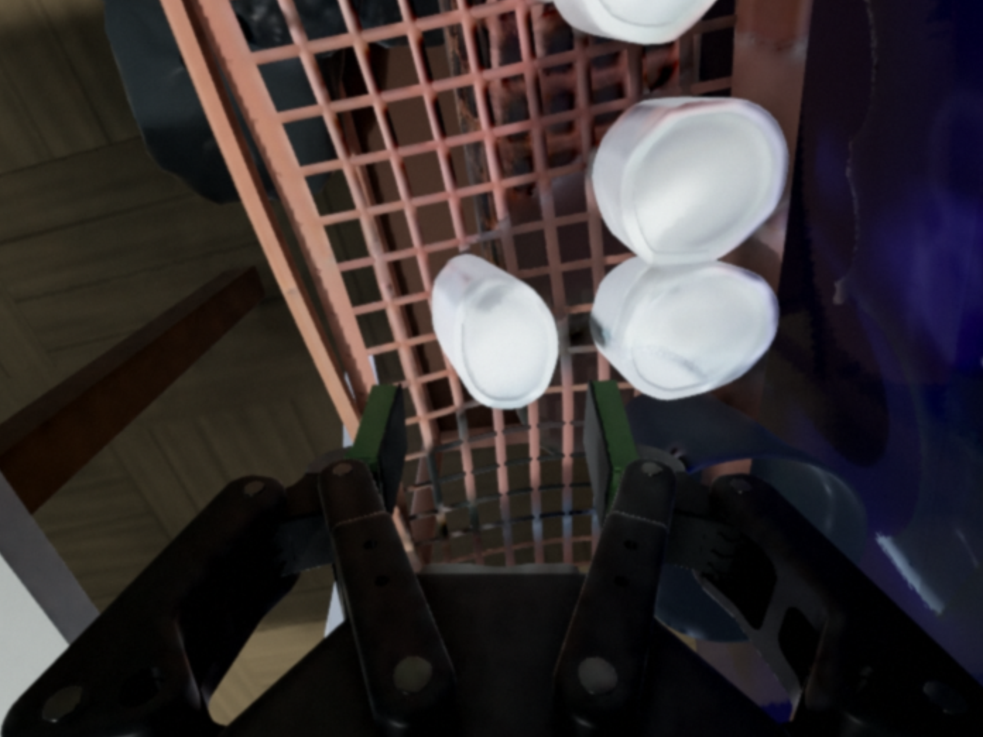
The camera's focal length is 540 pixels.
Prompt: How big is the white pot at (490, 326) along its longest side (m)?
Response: 0.069 m.

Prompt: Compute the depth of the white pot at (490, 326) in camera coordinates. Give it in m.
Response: 0.209 m.

